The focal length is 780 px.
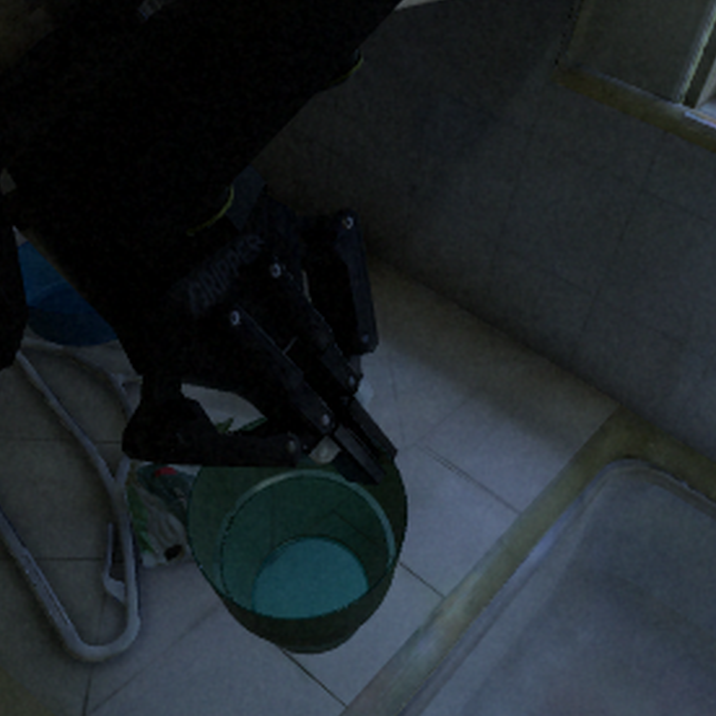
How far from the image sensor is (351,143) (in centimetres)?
80.7

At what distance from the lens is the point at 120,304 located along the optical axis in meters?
0.254

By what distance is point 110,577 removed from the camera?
0.521m

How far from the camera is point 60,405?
0.621 metres

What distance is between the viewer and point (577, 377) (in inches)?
29.24

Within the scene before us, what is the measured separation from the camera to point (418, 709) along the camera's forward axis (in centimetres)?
50.2

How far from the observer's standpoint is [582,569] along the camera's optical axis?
2.377 feet

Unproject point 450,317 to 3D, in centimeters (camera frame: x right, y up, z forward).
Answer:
(9.8, 3.8, 78.8)

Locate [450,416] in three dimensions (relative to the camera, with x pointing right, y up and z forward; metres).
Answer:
(0.085, -0.054, 0.679)

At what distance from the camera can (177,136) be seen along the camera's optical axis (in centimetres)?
16.4

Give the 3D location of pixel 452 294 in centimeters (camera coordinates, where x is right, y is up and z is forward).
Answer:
(10.2, 6.2, 80.3)

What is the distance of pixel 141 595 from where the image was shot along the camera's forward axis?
1.685 ft
